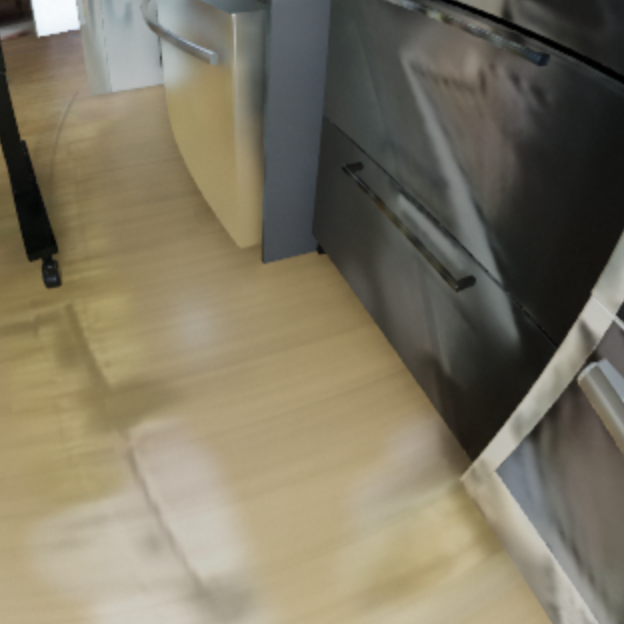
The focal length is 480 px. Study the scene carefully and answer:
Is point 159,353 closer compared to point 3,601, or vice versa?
point 3,601

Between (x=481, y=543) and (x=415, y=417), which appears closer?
(x=481, y=543)

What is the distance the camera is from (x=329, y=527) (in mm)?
762

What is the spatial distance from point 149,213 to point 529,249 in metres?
1.04

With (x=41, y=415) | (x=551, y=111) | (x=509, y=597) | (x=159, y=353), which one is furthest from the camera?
(x=159, y=353)

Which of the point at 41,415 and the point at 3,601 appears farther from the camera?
the point at 41,415

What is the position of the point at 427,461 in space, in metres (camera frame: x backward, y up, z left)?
(-0.857, -0.280, -0.213)

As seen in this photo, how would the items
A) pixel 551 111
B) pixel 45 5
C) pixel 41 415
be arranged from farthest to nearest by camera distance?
pixel 41 415 > pixel 45 5 > pixel 551 111

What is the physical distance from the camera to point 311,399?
931 mm

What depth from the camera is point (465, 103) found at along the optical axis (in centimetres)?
56.3

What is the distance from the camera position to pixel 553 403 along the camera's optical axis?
1.762 feet

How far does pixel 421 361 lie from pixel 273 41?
2.093 feet

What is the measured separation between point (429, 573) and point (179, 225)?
1.02 meters

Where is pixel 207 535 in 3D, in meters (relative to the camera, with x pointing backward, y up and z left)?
(-0.730, -0.373, 0.157)

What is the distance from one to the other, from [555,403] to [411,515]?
14.27 inches

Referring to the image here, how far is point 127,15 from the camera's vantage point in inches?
63.15

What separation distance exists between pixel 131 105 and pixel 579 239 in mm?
1807

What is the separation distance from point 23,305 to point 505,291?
1003mm

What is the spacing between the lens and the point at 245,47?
775mm

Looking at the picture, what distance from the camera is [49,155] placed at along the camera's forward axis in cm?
143.9

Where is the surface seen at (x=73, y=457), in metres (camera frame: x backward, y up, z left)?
(-0.780, -0.282, 0.416)

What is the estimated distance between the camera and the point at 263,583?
687 millimetres

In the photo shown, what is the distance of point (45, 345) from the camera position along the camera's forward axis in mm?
932
